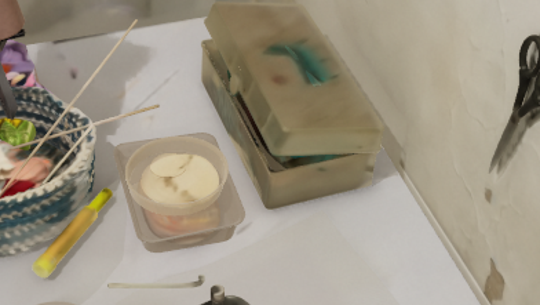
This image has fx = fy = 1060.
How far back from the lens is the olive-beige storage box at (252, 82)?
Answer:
1.25 meters
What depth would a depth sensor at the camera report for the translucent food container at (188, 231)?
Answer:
1.17 meters
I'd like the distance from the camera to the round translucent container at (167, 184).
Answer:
1.22 meters
